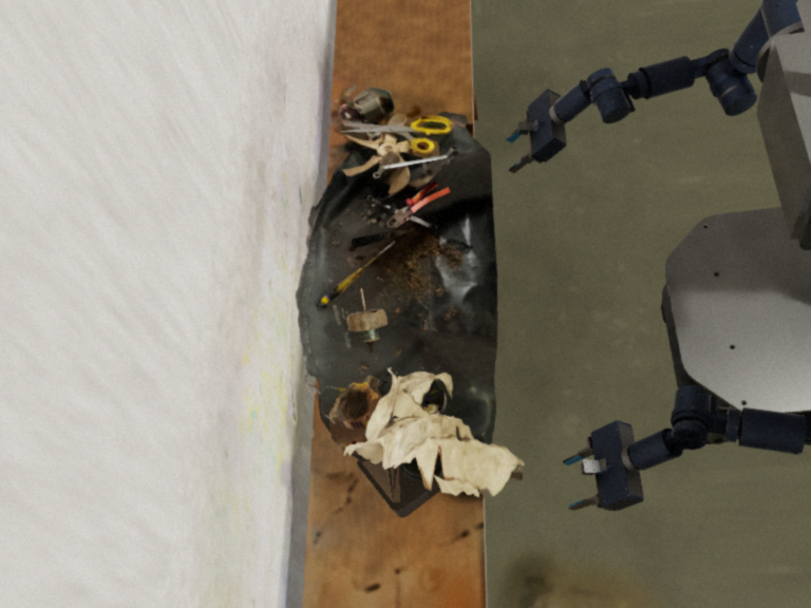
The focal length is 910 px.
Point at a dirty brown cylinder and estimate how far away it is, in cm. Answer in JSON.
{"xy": [351, 403], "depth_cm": 196.7}
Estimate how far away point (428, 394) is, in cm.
197.4
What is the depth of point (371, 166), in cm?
228.1
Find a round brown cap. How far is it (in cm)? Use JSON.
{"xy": [372, 320], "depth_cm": 205.3}
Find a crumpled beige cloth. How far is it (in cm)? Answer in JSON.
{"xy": [441, 432], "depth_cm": 185.0}
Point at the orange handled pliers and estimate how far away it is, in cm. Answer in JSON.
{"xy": [400, 217], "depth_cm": 225.1}
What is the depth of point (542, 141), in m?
2.142
